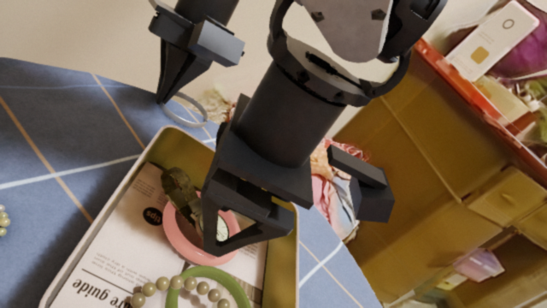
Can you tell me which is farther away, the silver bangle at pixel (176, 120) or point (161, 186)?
silver bangle at pixel (176, 120)

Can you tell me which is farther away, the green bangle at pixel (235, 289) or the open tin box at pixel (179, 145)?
open tin box

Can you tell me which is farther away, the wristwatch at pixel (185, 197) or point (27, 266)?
wristwatch at pixel (185, 197)

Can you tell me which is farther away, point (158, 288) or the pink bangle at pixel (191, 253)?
pink bangle at pixel (191, 253)

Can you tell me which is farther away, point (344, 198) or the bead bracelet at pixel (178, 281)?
point (344, 198)

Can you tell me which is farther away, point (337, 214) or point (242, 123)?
point (337, 214)

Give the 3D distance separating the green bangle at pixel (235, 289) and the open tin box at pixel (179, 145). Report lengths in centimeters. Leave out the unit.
14.0

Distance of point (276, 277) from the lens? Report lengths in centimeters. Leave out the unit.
32.1

